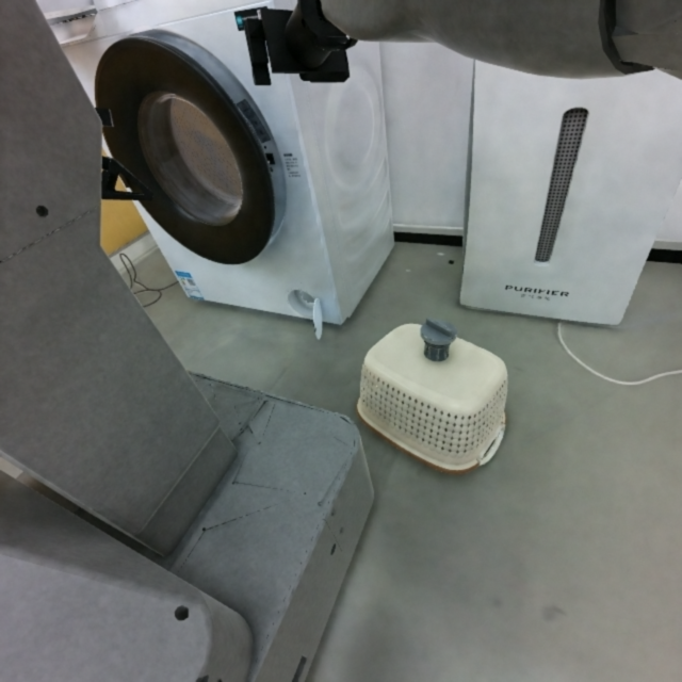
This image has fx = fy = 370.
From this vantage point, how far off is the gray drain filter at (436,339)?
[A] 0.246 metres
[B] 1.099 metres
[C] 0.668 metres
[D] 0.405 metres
C
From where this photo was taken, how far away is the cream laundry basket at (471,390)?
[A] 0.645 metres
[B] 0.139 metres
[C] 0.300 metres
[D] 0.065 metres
A
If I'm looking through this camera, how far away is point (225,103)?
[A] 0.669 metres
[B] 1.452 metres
A
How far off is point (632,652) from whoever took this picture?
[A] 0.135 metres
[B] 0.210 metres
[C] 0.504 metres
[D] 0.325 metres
C
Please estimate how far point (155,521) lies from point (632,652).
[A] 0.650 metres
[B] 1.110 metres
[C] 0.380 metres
A
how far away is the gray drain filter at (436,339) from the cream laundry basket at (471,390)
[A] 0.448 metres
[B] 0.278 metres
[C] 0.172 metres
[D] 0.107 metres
D
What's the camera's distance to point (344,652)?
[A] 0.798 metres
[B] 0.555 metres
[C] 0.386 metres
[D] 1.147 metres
B
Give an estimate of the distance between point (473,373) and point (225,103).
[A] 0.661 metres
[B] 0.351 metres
A
